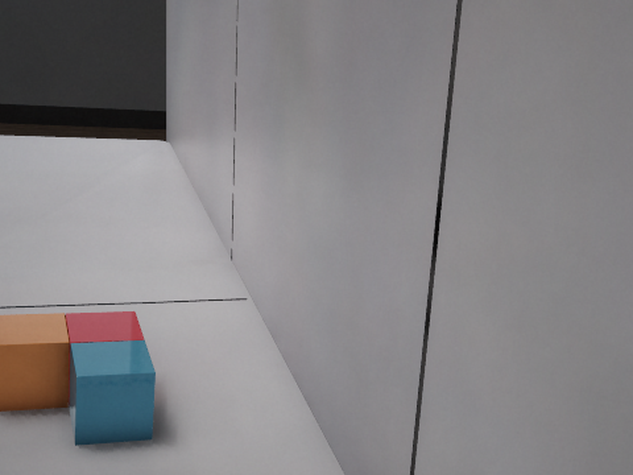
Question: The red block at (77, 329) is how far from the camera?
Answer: 0.563 m

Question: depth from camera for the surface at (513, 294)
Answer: 0.326 m

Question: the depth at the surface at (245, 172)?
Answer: 0.737 m

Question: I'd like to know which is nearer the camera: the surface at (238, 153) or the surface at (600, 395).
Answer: the surface at (600, 395)

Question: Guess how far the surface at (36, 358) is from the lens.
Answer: 0.544 m

